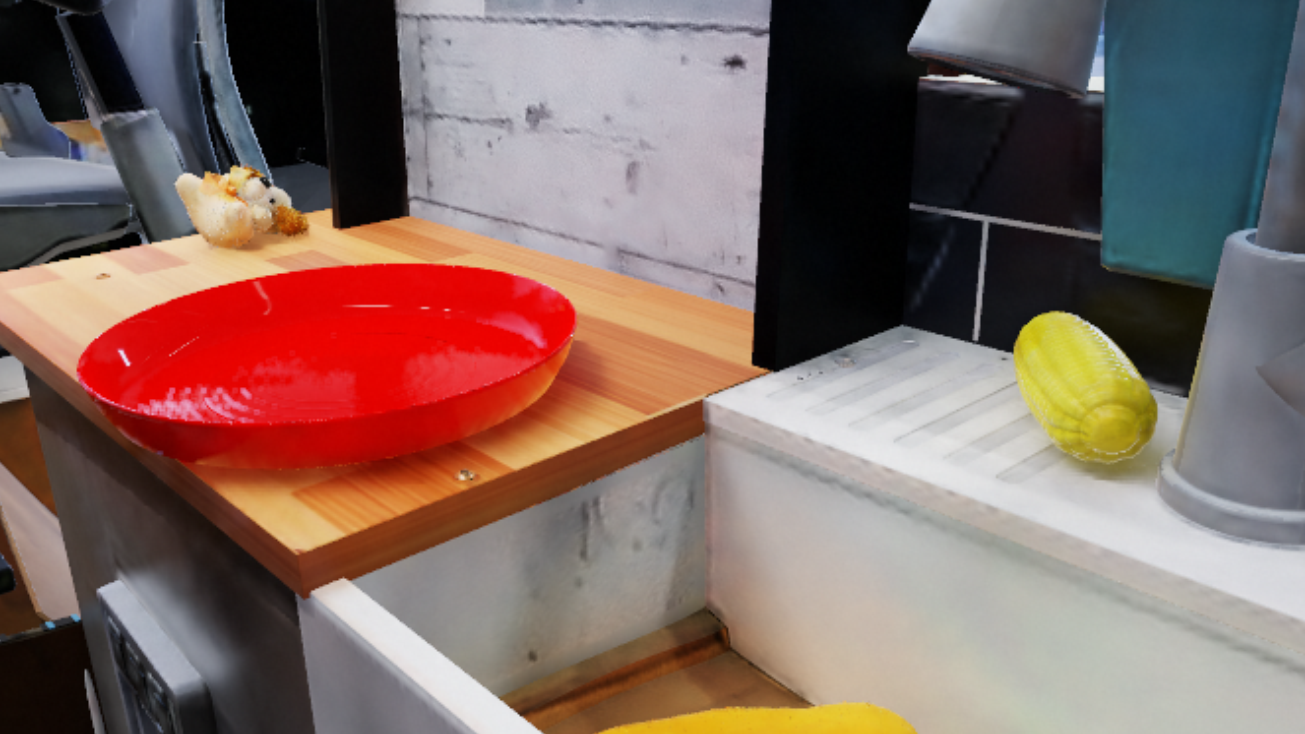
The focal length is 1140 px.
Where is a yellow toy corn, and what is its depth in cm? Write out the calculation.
Location: (1075, 396)
Edge pixels: (1037, 422), (1125, 355)
Size in the image = sqrt((1125 - 1037)^2 + (422 - 355)^2) = 111 px
Physical size: about 3.4 cm
Distance from the camera = focal length * physical size / size in the image = 1140 * 3.4 / 111 = 34.9 cm
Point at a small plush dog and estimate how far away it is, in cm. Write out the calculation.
Location: (213, 215)
Edge pixels: (189, 213), (288, 197)
Size in the image = sqrt((288 - 189)^2 + (213 - 197)^2) = 100 px
Physical size: about 5.7 cm
Distance from the camera = focal length * physical size / size in the image = 1140 * 5.7 / 100 = 65.0 cm
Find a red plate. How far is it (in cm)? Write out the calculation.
Location: (260, 361)
Edge pixels: (89, 393), (572, 339)
Size in the image = sqrt((572 - 89)^2 + (393 - 339)^2) = 486 px
Physical size: about 17.7 cm
Distance from the camera = focal length * physical size / size in the image = 1140 * 17.7 / 486 = 41.5 cm
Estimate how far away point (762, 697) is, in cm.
41.3
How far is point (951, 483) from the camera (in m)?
0.340
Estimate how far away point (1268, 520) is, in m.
0.295
